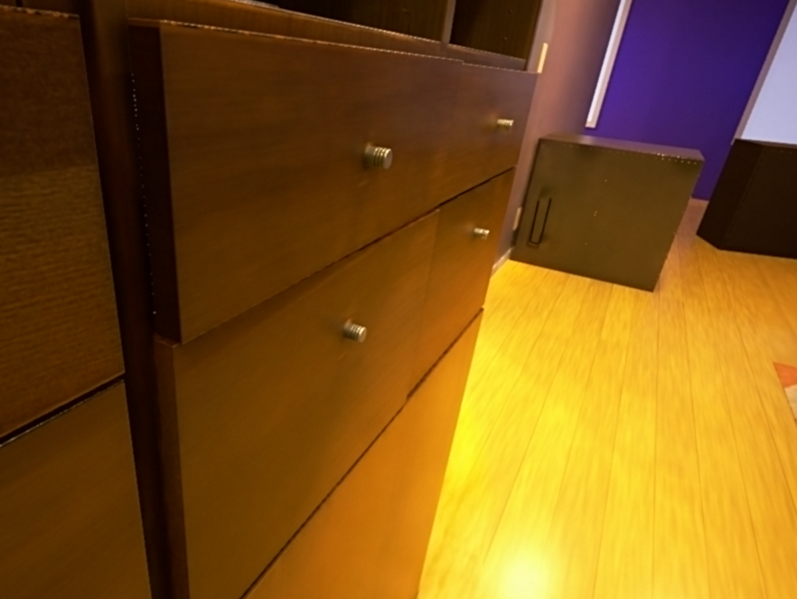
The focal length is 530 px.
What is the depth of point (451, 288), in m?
0.657
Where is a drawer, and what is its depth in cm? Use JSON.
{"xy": [243, 204], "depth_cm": 24.1}
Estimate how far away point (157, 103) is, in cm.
18.8
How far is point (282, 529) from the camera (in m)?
0.407
